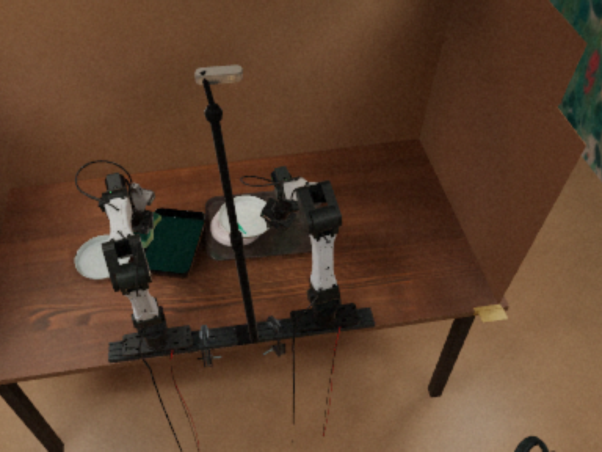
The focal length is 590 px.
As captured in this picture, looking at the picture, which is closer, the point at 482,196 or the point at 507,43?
the point at 507,43

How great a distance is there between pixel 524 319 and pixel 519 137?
132.9 cm

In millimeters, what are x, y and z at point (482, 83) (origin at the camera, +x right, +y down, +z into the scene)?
(544, -428, 1815)

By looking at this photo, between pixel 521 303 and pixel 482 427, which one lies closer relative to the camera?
pixel 482 427

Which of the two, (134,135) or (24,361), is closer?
(24,361)

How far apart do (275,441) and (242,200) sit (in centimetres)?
99.3

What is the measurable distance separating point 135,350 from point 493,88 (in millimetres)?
1285

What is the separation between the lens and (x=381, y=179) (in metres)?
2.207

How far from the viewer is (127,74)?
6.265ft

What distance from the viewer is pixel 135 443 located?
7.573 ft

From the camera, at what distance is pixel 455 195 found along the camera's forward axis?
207.9 cm

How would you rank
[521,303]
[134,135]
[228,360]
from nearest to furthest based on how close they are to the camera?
[134,135] → [228,360] → [521,303]

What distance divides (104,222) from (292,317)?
0.790 meters

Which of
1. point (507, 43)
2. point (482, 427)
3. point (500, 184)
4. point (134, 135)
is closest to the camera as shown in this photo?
point (507, 43)

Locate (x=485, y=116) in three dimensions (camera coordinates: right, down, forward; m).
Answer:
(0.554, -0.329, 1.816)

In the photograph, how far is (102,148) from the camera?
2104mm

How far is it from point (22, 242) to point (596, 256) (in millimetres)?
2586

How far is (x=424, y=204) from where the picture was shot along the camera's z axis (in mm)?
2125

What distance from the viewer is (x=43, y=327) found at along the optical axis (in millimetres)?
1772

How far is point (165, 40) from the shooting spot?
1848 mm

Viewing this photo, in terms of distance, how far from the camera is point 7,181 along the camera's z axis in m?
2.130

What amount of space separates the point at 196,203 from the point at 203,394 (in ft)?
2.804

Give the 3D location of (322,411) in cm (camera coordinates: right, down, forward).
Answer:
(8.5, 75.7, 241.2)
